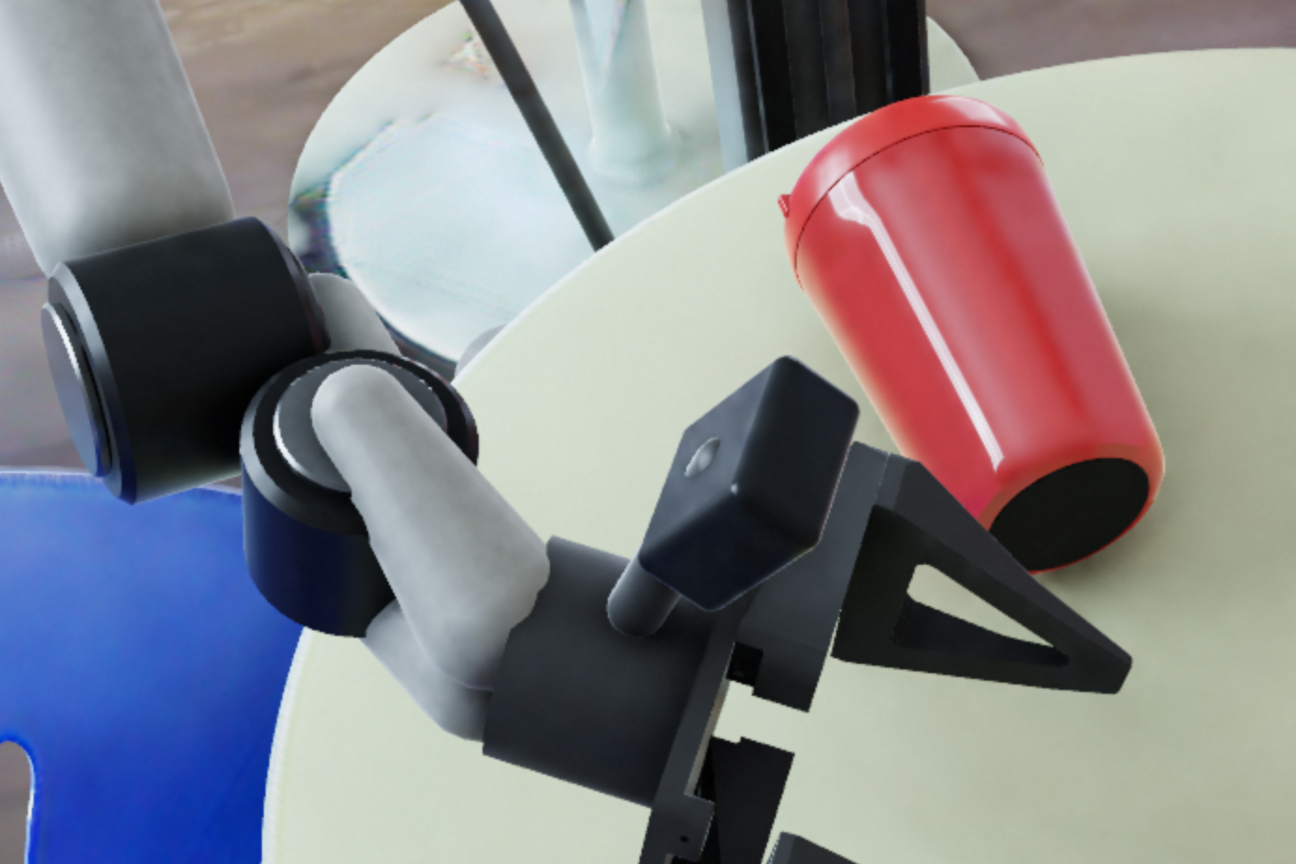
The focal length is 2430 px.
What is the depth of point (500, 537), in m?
0.57
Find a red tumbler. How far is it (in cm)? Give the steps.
Position in the image: (1010, 389)
Endpoints: (884, 149), (1088, 557)
Span in the image = √((1088 - 884)² + (557 - 149)²) = 456 px
True span ≈ 13.9 cm
Depth = focal length · true span / span in the image = 2430 · 13.9 / 456 = 74.1 cm
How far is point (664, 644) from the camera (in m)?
0.57
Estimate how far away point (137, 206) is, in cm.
61.8
